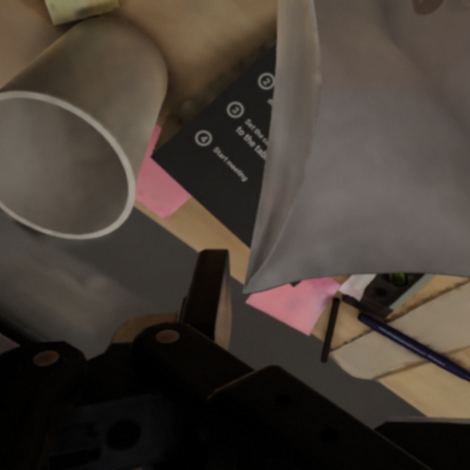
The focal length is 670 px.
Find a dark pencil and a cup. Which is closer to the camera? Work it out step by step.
Dark pencil: pixel (335, 300), depth ≈ 59.4 cm
Cup: pixel (63, 166), depth ≈ 44.6 cm
Depths: 44.6 < 59.4
Answer: cup
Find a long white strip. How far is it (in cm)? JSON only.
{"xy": [360, 282], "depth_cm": 54.7}
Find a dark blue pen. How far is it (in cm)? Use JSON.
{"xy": [377, 325], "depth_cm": 59.9}
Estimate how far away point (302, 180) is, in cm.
15.5
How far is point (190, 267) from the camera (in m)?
2.08
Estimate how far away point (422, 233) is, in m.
0.17
